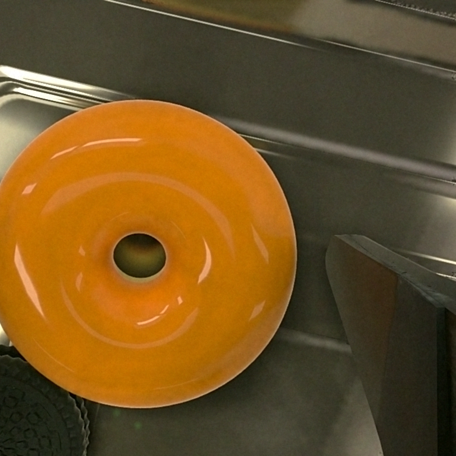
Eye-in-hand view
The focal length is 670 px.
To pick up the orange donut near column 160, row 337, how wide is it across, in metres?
around 0.067 metres
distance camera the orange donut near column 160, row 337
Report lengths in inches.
around 5.7 inches
